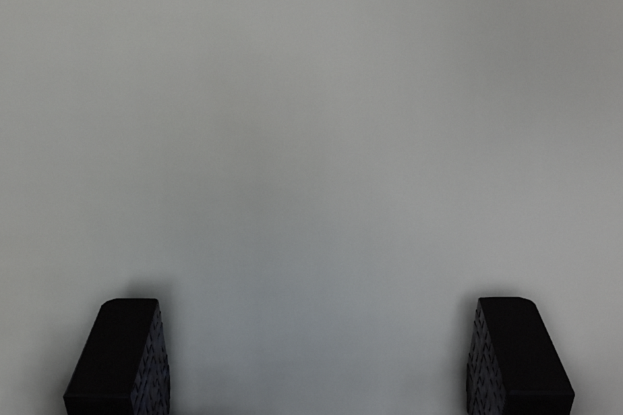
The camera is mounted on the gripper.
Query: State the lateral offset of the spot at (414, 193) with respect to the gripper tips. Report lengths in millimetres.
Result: 14 right
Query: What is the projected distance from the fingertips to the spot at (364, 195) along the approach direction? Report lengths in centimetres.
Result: 1.8
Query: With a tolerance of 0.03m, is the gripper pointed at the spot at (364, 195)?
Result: yes
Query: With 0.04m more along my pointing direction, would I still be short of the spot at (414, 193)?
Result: no
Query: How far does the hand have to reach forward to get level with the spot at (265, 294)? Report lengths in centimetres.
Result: 1.0
